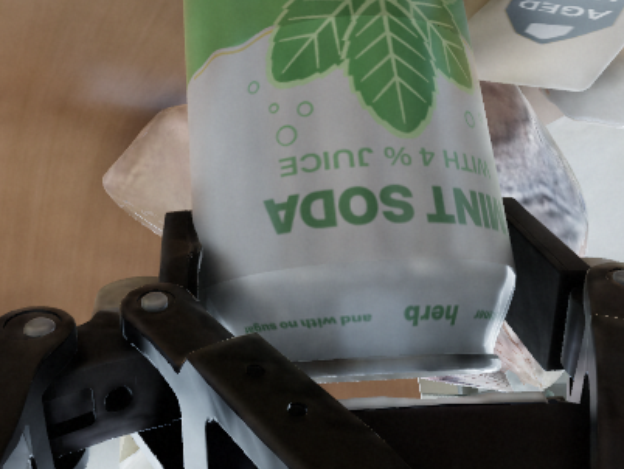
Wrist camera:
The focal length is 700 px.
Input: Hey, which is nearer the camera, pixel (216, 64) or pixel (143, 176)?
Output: Pixel (216, 64)
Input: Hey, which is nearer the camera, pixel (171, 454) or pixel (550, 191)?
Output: Pixel (171, 454)
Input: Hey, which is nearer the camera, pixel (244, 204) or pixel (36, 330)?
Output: Pixel (36, 330)
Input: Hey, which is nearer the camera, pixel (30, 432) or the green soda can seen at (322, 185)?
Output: Pixel (30, 432)
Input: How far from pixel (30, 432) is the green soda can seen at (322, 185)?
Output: 62 millimeters
